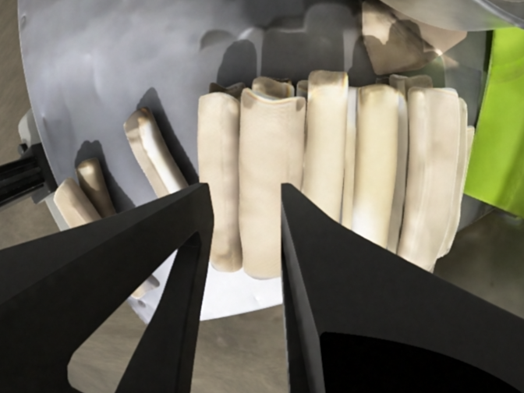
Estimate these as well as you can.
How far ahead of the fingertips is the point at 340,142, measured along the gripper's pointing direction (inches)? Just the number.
1.9

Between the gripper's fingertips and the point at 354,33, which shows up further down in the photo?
the gripper's fingertips

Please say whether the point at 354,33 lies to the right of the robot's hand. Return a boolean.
true

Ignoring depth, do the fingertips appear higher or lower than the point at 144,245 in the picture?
higher

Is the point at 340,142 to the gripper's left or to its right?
right

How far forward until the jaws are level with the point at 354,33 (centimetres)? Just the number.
10.1

